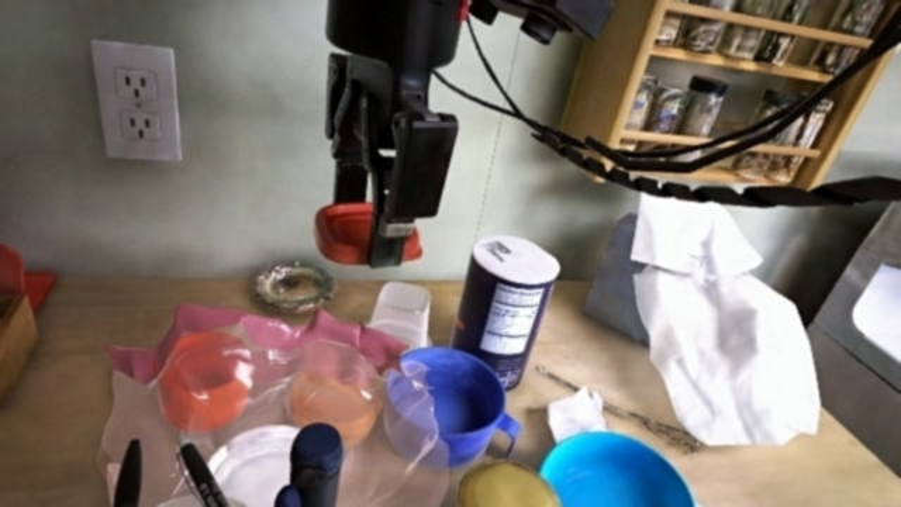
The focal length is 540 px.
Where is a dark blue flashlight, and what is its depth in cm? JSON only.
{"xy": [314, 475], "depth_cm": 25.9}
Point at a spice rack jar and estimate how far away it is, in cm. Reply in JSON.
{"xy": [706, 41], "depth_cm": 55.1}
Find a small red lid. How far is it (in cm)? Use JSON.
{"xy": [345, 242], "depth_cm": 34.2}
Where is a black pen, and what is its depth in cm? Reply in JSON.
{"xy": [211, 496], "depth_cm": 31.6}
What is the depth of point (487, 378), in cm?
50.5
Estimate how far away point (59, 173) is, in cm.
53.4
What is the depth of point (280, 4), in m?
0.51
